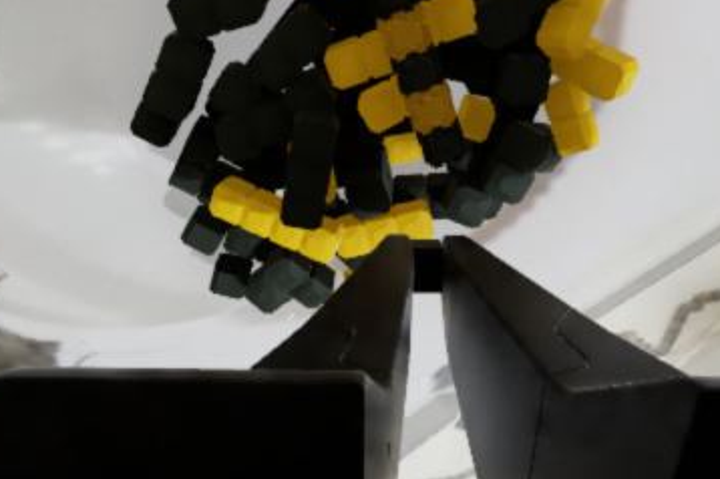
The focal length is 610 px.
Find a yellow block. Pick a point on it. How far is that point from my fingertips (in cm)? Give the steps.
Where the fingertips would meet: pixel (419, 261), depth: about 11.4 cm
Yellow block: pixel (562, 103), depth: about 11.8 cm
Ahead = object depth - fingertip depth = 11.8 - 11.4 = 0.4 cm
Right of the fingertips: about 2.8 cm
Down from the fingertips: about -3.0 cm
Distance = sqrt(ahead^2 + right^2 + down^2) = sqrt(0.4^2 + 2.8^2 + (-3.0)^2) = 4.1 cm
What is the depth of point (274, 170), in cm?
12.9
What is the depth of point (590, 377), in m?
0.062
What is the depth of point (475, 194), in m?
0.124
